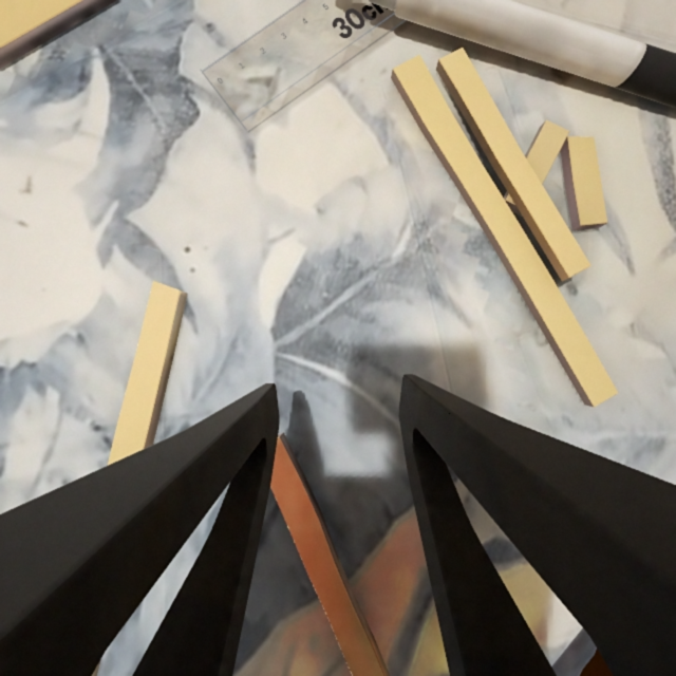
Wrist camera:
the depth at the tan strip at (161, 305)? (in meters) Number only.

0.102

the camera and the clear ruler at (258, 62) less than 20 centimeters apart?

Yes.

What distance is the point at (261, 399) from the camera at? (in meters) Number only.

0.064

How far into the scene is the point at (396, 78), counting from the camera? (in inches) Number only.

4.2

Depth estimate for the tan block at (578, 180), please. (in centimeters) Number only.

10.5

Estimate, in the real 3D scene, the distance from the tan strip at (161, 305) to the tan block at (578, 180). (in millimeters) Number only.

159

